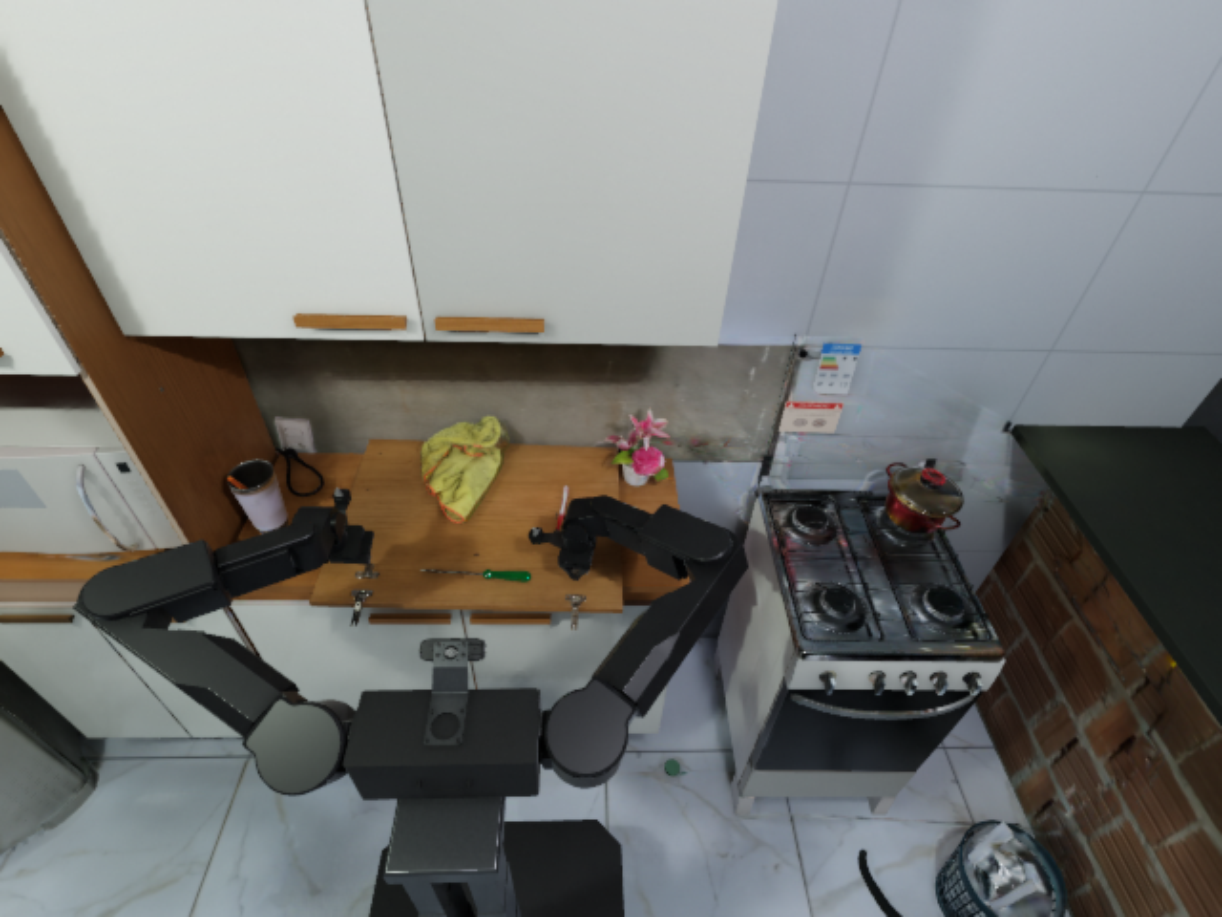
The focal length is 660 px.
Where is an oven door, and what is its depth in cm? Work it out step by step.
Pixel: (829, 719)
Endpoints: (766, 725), (954, 725)
Span in the image = 954 - 766 = 188 px
Actual span: about 46.8 cm
Depth = focal length * actual span / span in the image = 660 * 46.8 / 188 = 164.3 cm
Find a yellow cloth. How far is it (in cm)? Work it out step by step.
Pixel: (484, 444)
Endpoints: (437, 498), (486, 416)
Span in the image = sqrt((486 - 437)^2 + (498 - 416)^2) = 96 px
Actual span: about 24.5 cm
Depth = focal length * actual span / span in the image = 660 * 24.5 / 96 = 168.4 cm
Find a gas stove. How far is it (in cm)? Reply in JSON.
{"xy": [749, 650], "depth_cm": 185.8}
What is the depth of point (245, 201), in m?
0.996
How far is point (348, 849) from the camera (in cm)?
188.8
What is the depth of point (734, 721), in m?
2.027
